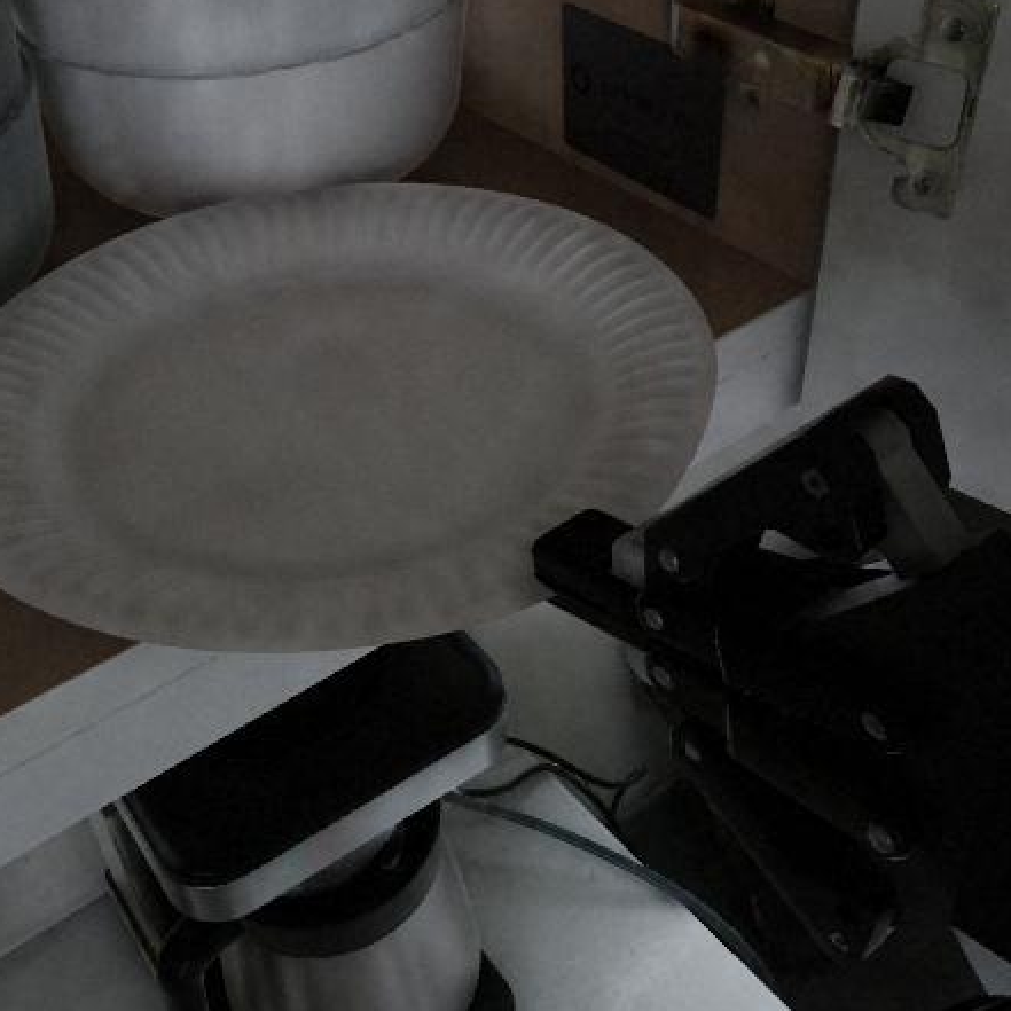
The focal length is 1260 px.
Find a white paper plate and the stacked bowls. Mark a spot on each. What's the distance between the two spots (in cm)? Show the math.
White paper plate: at (296, 381), depth ≈ 38.3 cm
Stacked bowls: at (296, 113), depth ≈ 43.1 cm
Offset in the image plane ≈ 9.5 cm
Depth offset = 43.1 - 38.3 = 4.8 cm
Total distance = sqrt(offset in the image plane^2 + depth offset^2) = sqrt(9.5^2 + 4.8^2) = 10.6 cm
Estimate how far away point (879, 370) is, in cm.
41.9
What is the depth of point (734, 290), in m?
0.431
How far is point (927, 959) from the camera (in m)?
1.220
